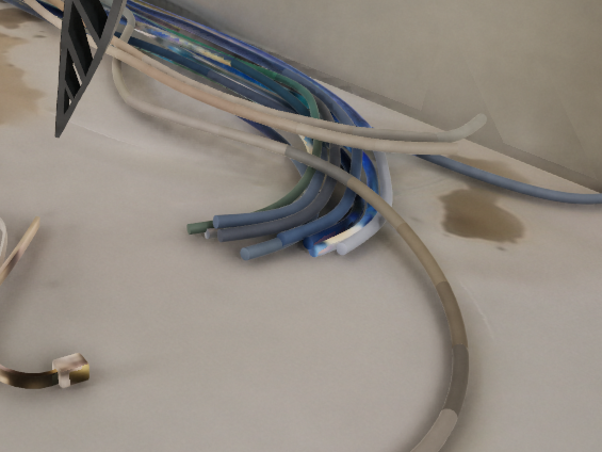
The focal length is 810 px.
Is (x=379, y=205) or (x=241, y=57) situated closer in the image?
(x=379, y=205)

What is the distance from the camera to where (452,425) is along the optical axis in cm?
26.6

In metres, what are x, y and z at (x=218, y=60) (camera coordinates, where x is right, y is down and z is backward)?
(-0.055, -0.111, -0.548)

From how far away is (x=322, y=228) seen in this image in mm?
368

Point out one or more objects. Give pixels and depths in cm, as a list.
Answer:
- blue cable (239, 50): 58.1 cm
- cable tie (74, 368): 25.0 cm

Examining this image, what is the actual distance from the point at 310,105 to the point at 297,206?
5.11 inches

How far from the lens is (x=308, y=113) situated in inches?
19.01

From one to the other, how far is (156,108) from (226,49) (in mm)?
156

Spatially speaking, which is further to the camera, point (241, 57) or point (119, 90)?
point (241, 57)

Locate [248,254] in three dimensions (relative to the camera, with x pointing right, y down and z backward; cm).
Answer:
(-2.2, 1.2, -33.9)

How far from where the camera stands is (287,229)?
359 millimetres

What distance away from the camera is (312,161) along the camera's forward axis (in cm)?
40.5

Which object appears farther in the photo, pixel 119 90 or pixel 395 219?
pixel 119 90

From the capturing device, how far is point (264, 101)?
510mm

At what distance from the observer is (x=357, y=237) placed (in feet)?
1.204

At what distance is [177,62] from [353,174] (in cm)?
19.8

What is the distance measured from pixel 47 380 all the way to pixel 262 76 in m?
0.315

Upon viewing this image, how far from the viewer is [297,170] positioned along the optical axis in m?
0.432
